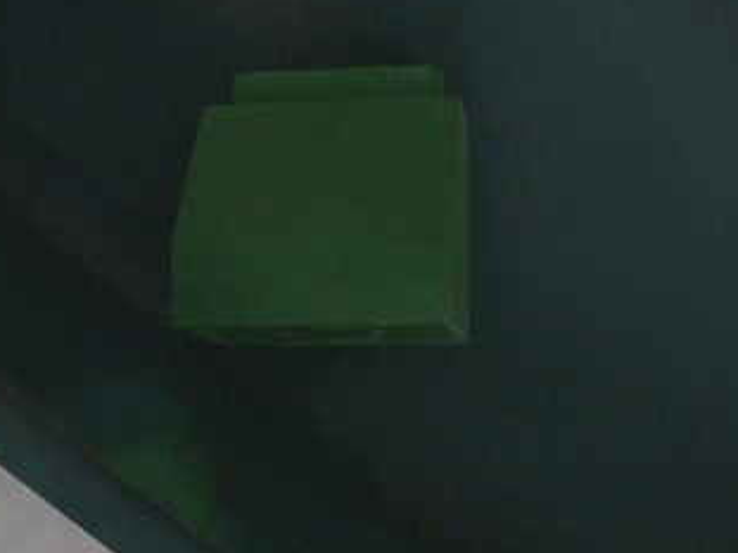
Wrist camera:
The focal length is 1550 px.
Input: From this vantage point, how far off is the surface at (658, 471)?
Output: 0.197 meters
Input: From this vantage point, how far off is the green toy brick seen at (295, 200)?
Output: 0.178 meters
Input: From this vantage point, how far off is the surface at (79, 304)?
Output: 0.199 meters
Input: From this vantage point, how far off is the surface at (487, 200)?
Output: 0.203 meters
